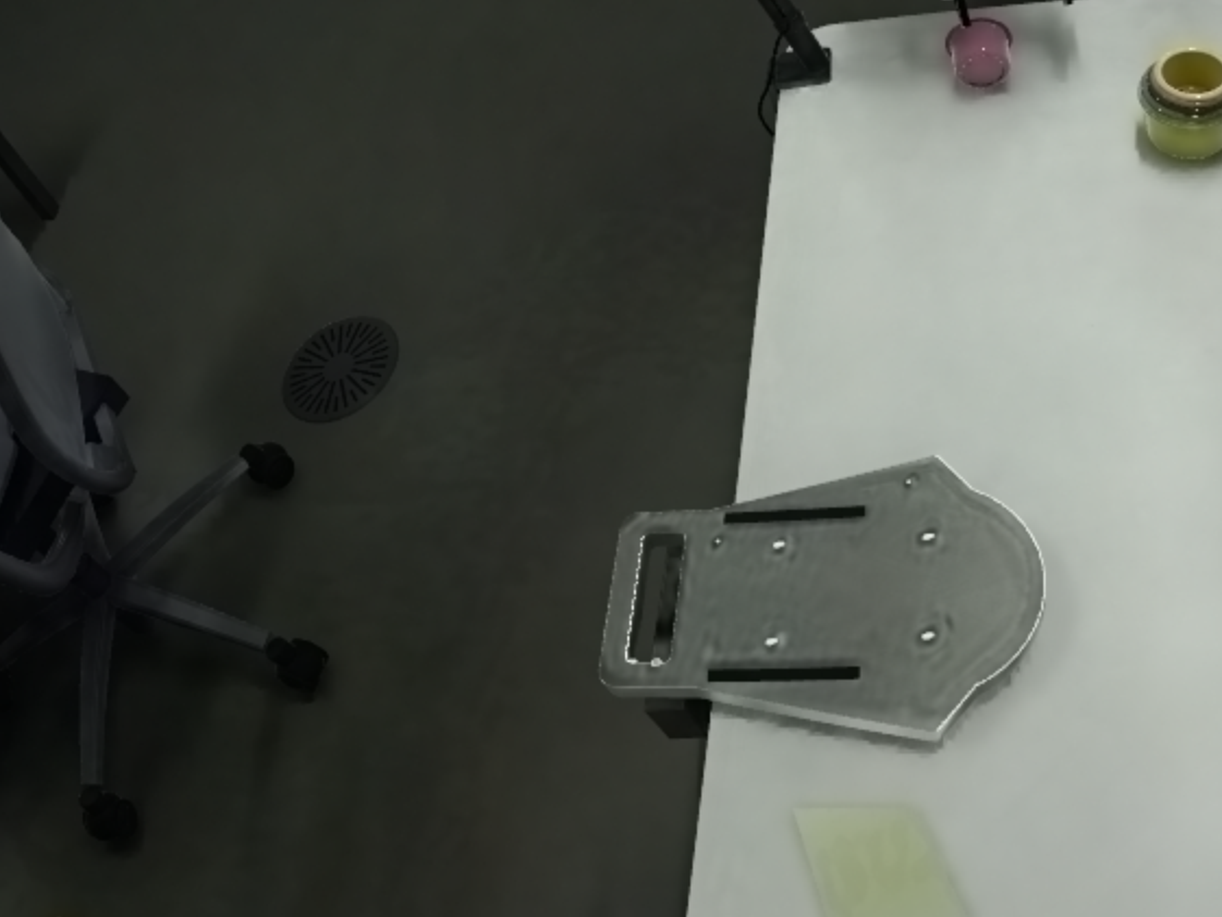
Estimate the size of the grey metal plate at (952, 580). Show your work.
True span ≈ 28.2 cm
Opposite edges: (609, 593), (1045, 600)
Apparent span = sqrt((1045 - 609)^2 + (600 - 593)^2) = 436 px
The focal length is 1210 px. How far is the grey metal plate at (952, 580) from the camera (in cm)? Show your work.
Distance = focal length * true span / apparent span = 1210 * 28.2 / 436 = 78.3 cm
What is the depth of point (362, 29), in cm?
257.9
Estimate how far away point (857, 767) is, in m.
0.685
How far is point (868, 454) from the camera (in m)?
0.829
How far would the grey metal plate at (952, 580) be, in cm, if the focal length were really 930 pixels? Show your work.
Distance = focal length * true span / apparent span = 930 * 28.2 / 436 = 60.2 cm
